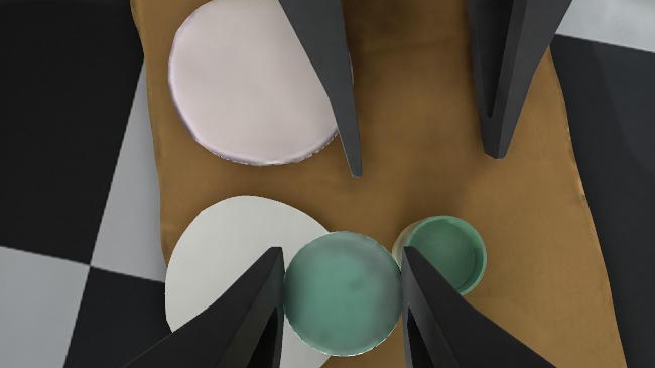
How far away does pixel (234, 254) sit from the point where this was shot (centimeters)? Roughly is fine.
Roughly 18 centimeters from the viewpoint.
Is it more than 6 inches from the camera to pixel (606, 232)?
yes
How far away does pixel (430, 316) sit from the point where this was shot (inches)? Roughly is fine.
I'd say 3 inches.
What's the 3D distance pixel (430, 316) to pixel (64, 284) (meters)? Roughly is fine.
That's roughly 0.17 meters.
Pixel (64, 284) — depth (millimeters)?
195 millimeters.
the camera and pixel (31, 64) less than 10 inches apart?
yes
